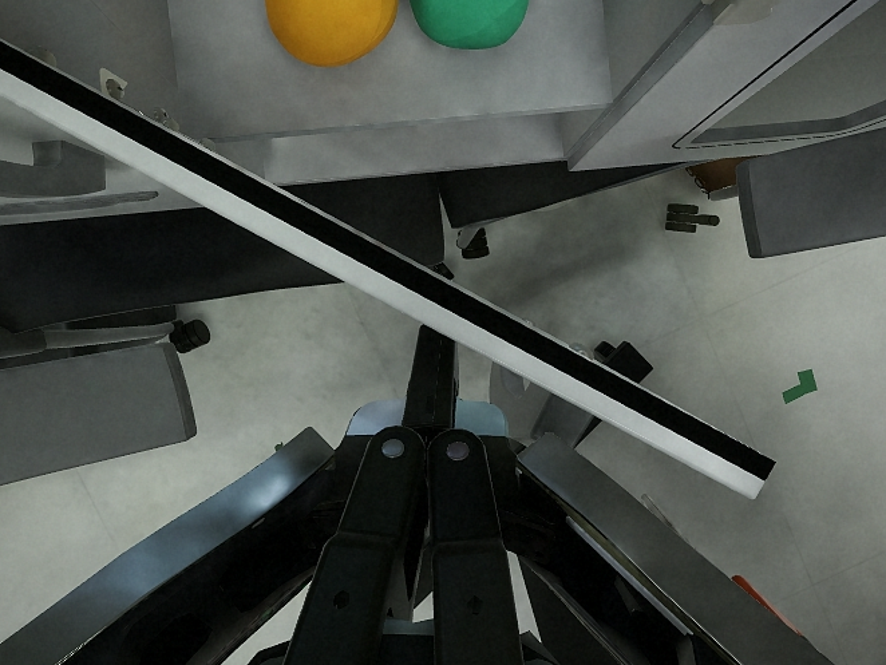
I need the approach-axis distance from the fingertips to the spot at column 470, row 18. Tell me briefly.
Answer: Around 15.4 cm forward.
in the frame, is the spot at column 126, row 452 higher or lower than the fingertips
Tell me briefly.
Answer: The spot at column 126, row 452 is lower in the frame.
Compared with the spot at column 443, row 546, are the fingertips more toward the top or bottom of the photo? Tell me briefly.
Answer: The fingertips are nearer the top of the photo than the spot at column 443, row 546.
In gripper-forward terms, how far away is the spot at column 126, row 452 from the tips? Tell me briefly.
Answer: The spot at column 126, row 452: 4.3 cm.
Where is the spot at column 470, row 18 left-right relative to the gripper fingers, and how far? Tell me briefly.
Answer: I'd say 1.0 cm right.
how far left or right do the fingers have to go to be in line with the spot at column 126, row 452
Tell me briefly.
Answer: About 16.2 cm left.
